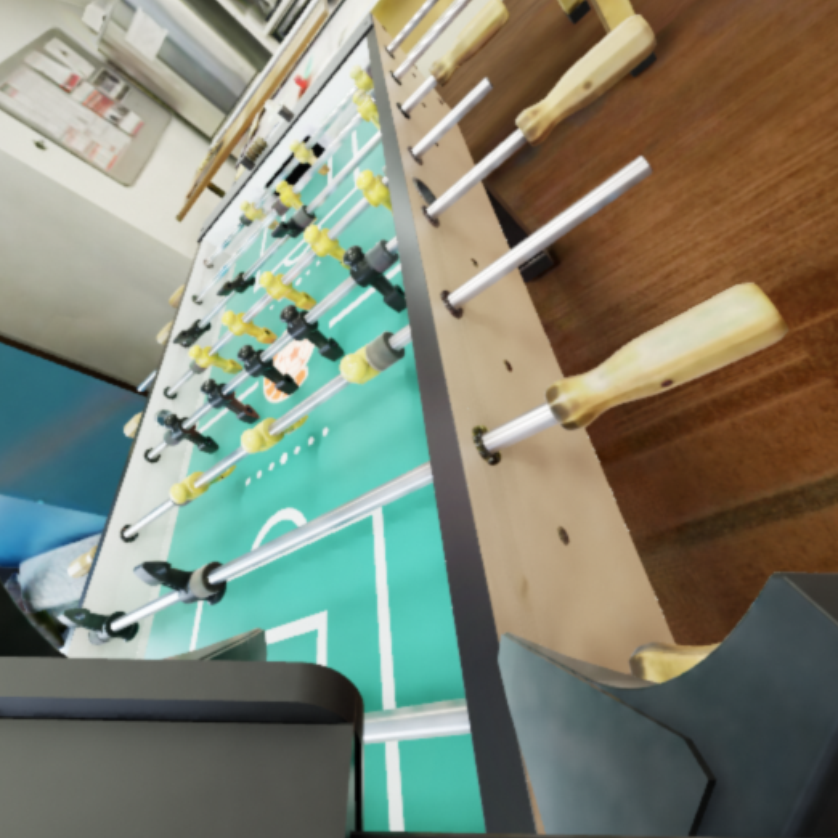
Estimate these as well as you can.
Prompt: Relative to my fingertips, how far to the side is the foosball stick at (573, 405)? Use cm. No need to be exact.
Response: right: 11cm

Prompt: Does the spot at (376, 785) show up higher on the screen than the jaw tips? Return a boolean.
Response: false

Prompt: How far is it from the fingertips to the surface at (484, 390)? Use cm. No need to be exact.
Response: 25cm

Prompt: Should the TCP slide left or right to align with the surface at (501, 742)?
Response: right

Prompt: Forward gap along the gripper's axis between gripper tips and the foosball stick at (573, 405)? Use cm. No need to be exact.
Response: 15cm

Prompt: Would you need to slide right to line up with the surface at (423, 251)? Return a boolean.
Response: true

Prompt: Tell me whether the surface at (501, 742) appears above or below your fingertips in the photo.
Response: below

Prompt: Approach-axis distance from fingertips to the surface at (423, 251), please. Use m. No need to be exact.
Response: 0.35m

